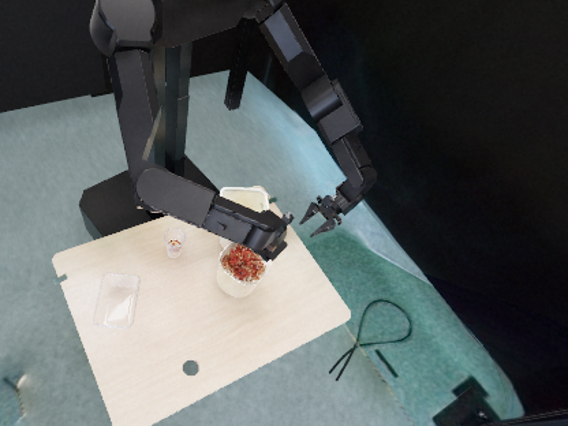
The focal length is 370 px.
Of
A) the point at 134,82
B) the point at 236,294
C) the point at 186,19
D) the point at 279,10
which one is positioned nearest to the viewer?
the point at 134,82

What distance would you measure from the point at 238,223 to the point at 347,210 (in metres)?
0.47

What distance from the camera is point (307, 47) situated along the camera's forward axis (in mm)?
1105

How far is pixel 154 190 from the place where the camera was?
2.496 feet

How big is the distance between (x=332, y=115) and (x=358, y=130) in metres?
0.09

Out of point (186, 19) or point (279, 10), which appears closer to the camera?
point (186, 19)

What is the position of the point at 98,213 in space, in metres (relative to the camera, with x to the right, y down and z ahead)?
(-0.832, -0.005, 1.588)

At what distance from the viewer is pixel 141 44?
0.78 metres

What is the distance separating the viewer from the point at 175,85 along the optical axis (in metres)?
1.20

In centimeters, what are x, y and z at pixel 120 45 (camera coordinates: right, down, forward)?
(-33.2, -34.2, 75.8)

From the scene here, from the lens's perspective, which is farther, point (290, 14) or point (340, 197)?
point (340, 197)

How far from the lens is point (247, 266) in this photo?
3.543 feet

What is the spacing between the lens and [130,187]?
1719mm

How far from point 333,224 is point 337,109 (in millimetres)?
331

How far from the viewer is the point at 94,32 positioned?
0.79m

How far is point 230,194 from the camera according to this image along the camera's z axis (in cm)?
124.2

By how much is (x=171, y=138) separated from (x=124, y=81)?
60.6 centimetres

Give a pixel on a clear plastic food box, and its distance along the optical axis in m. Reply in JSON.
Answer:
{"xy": [114, 307], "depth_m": 1.021}
